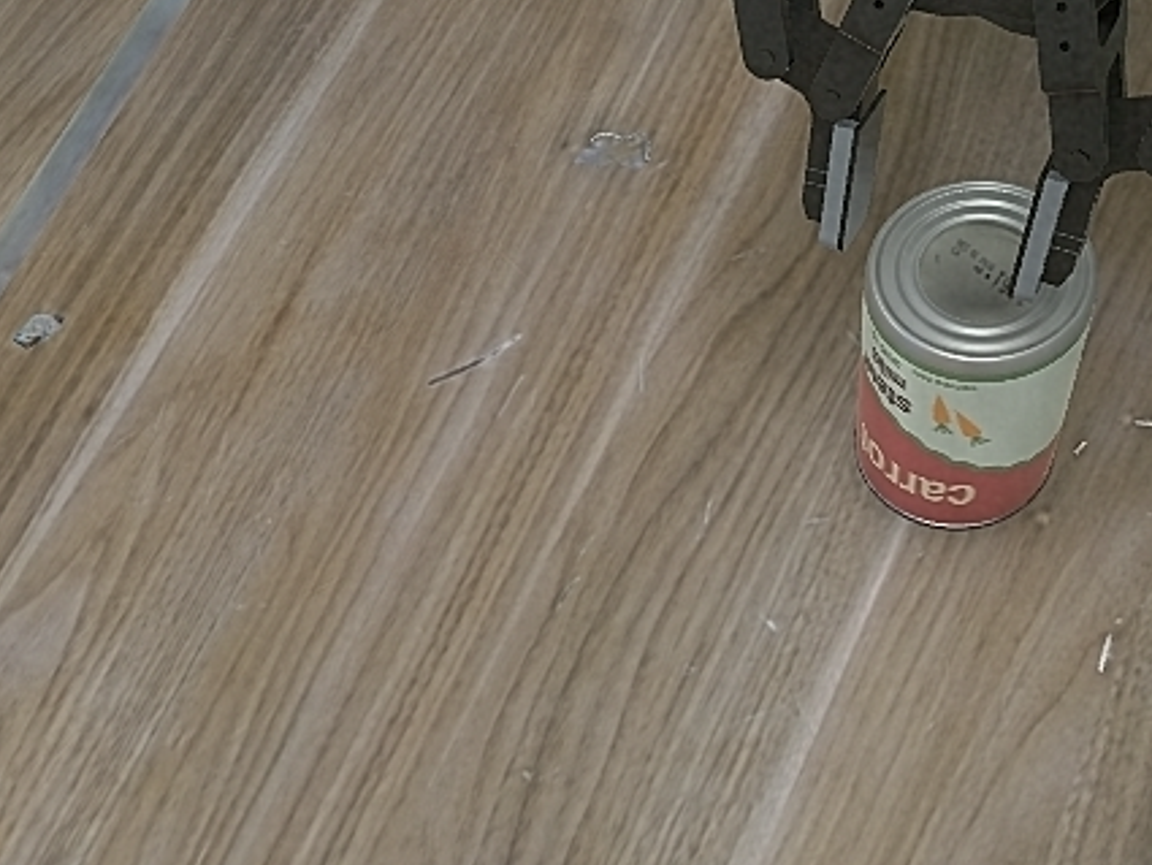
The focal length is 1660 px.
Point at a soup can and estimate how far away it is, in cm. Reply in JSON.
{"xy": [988, 402], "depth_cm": 47.3}
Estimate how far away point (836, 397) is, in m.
0.57
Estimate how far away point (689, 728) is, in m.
0.53
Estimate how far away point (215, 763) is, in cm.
54.9
